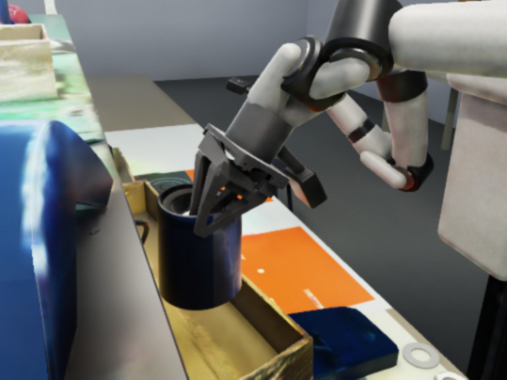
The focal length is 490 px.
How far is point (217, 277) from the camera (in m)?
0.54
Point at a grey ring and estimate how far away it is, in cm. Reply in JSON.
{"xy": [407, 354], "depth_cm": 79.8}
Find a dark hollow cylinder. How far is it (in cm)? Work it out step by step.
Position in the image: (195, 257)
Endpoints: (158, 246), (241, 246)
Apparent size = 241 - 158 = 83 px
Actual size: about 9.2 cm
Depth = focal length * actual size / apparent size = 490 * 9.2 / 83 = 54.3 cm
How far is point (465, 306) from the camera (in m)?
2.15
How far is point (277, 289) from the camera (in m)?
0.96
